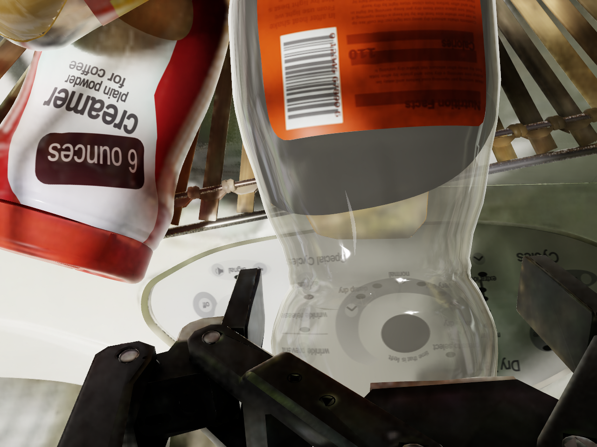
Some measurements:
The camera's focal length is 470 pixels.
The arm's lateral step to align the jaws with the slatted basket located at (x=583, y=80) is 0.09 m right.
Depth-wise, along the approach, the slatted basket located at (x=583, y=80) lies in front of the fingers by 0.06 m.
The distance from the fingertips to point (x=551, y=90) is 0.11 m.
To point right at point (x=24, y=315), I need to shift 0.21 m left and 0.09 m down.
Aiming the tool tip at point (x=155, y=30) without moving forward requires 0.08 m left and 0.08 m up.
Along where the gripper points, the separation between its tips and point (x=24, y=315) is 0.12 m.
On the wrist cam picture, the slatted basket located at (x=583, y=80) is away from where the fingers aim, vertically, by 0.06 m up.
